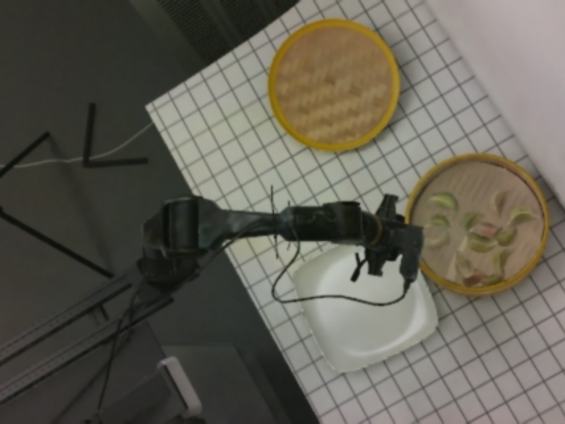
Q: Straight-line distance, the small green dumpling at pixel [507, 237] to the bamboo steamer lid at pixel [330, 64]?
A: ~0.49 m
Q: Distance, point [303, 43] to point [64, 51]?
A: ~1.23 m
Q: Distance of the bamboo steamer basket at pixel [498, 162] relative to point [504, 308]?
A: ~0.27 m
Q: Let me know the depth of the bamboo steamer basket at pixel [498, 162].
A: ~1.94 m
